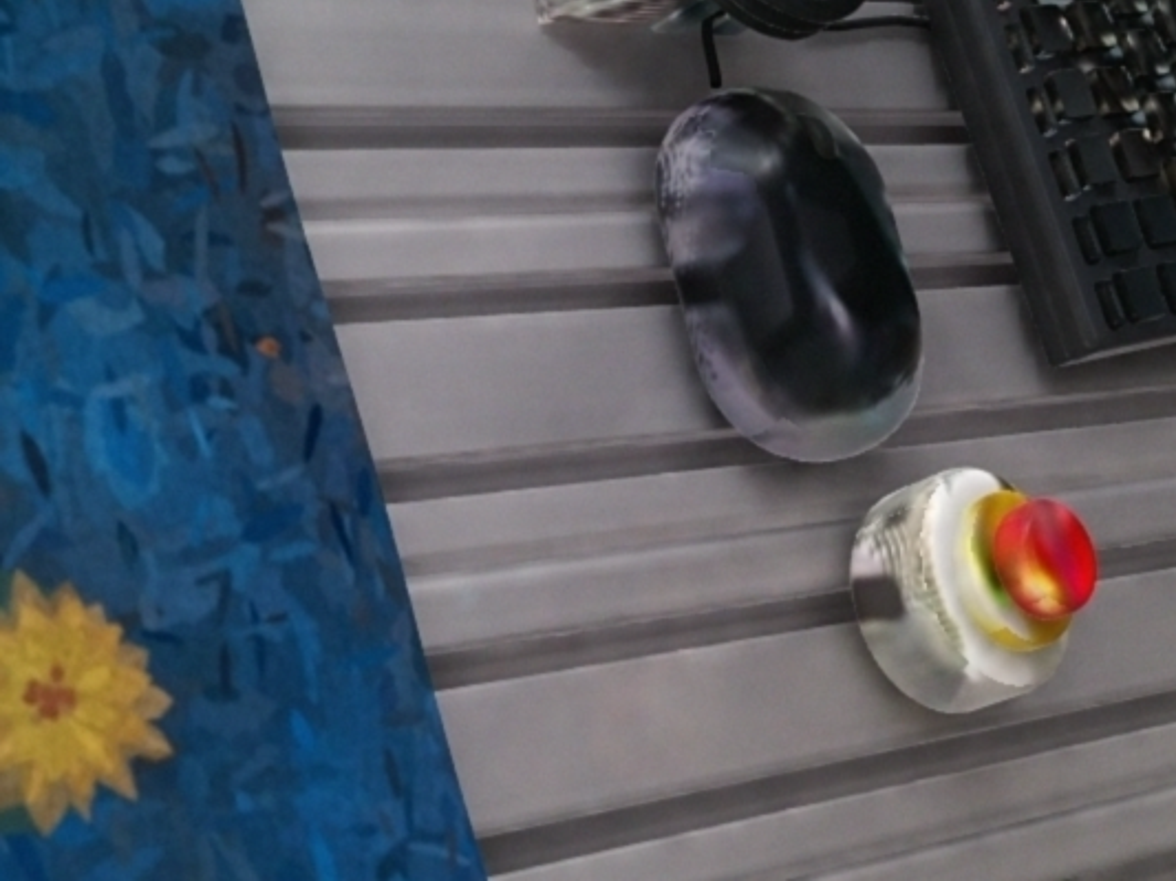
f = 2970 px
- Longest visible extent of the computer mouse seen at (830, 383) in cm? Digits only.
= 9.0
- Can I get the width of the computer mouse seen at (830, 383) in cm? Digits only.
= 5.5
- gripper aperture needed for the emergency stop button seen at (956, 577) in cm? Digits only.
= 5.6
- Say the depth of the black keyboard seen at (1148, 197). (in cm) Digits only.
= 78.8
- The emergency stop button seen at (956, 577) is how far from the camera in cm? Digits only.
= 68.5
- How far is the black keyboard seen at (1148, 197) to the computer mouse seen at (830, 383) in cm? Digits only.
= 14.8
